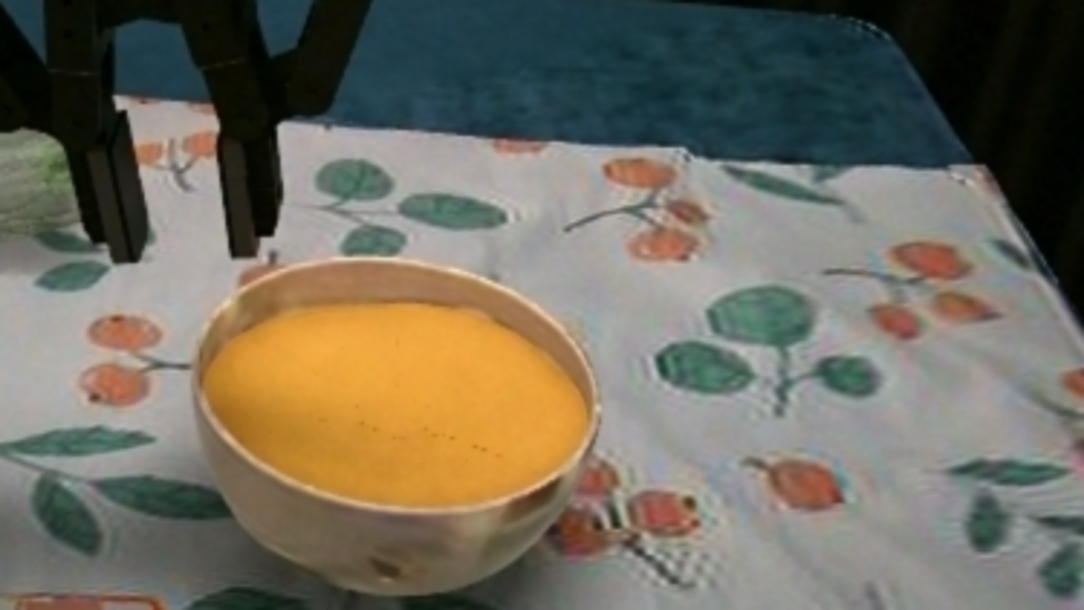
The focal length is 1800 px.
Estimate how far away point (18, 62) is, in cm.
47.5
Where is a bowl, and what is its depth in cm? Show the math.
Pixel: (310, 524)
Opposite edges: (196, 426), (598, 426)
Span in the image = 598 - 196 = 402 px
Physical span: about 11.6 cm
Distance from the camera = focal length * physical span / span in the image = 1800 * 11.6 / 402 = 51.9 cm
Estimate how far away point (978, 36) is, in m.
0.98
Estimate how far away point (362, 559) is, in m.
0.48
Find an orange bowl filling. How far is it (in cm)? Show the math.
Pixel: (406, 417)
Opposite edges: (358, 398), (427, 427)
Span in the image = sqrt((427 - 358)^2 + (427 - 398)^2) = 75 px
Physical span: about 2.3 cm
Distance from the camera = focal length * physical span / span in the image = 1800 * 2.3 / 75 = 55.2 cm
